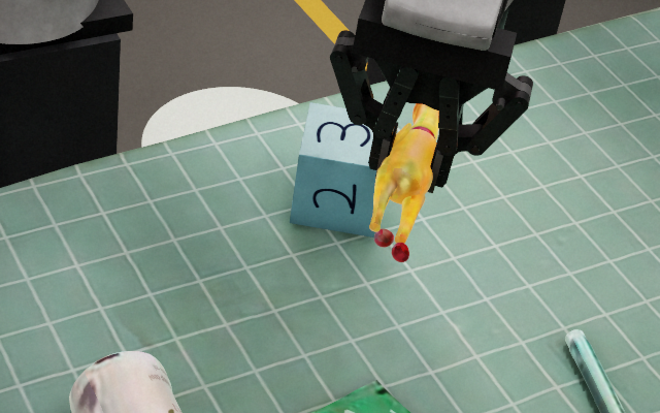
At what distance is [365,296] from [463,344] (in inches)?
3.21

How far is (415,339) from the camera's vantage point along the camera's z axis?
1.062m

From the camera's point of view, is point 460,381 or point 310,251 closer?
point 460,381

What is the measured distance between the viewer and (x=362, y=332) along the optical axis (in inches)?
41.75

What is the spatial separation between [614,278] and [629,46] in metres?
0.328

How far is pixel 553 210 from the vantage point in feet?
3.907

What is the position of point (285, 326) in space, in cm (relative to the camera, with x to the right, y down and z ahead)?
(-3.2, 8.7, 105.6)

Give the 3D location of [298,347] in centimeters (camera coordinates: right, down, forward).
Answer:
(-2.2, 10.0, 104.2)

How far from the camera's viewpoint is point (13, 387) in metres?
0.982

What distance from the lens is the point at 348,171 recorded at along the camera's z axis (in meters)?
1.098

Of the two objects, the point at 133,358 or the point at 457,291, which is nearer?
the point at 133,358

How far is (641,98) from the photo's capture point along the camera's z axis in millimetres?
1324

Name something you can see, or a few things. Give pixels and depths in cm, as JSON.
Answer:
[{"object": "yellow rubber chicken", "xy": [407, 175], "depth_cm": 97.4}]

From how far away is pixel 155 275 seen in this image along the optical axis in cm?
107.9

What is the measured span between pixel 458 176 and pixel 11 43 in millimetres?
396

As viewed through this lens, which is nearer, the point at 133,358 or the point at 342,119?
the point at 133,358

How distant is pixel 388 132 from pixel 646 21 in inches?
21.24

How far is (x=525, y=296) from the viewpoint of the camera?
1.110 meters
